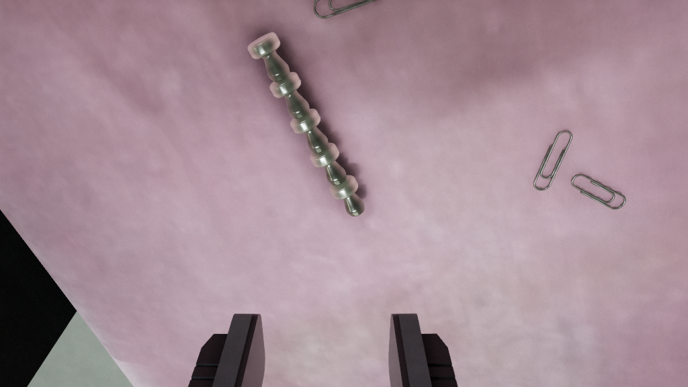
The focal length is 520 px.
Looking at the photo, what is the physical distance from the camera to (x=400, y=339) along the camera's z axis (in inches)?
5.17

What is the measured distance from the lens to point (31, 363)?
1.251 ft

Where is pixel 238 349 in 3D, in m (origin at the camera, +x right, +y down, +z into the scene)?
(-0.026, 0.038, 0.129)

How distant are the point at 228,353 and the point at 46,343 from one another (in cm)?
34.5

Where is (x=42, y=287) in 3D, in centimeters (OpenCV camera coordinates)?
(-23.6, 7.3, 41.1)

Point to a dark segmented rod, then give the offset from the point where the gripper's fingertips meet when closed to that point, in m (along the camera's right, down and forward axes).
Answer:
[306,118], offset (-0.009, -0.072, 0.057)

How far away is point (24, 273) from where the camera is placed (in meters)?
0.397

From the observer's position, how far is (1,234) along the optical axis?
385 millimetres

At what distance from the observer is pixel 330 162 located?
0.207 m

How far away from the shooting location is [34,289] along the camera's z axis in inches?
15.84

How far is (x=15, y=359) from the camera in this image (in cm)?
36.8

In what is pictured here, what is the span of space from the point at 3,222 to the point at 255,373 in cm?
34.3

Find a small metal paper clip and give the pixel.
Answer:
(547, 157)

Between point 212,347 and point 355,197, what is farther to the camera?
point 355,197

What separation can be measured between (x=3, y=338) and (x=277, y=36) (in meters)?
0.316

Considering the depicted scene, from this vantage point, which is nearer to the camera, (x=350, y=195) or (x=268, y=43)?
(x=268, y=43)

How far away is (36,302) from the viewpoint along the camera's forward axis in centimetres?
40.1

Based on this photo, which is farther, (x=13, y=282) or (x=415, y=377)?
(x=13, y=282)

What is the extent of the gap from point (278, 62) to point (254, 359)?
0.106 meters
